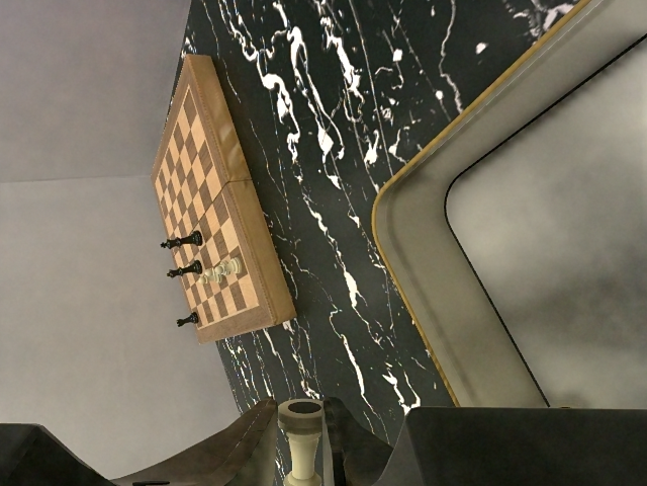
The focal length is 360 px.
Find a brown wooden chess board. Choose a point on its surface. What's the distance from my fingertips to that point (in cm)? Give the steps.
Where the fingertips would meet: pixel (304, 391), depth ~ 12.3 cm
Brown wooden chess board: pixel (189, 196), depth ~ 44.3 cm
Forward = object depth - fingertip depth = 44.3 - 12.3 = 32.0 cm
Right of the fingertips ~ -15.9 cm
Down from the fingertips ~ -10.7 cm
Total distance = sqrt(forward**2 + right**2 + down**2) = sqrt(32.0**2 + (-15.9)**2 + (-10.7)**2) = 37.3 cm
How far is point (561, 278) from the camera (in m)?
0.15
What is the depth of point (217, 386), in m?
0.58
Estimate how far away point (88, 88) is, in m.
0.46
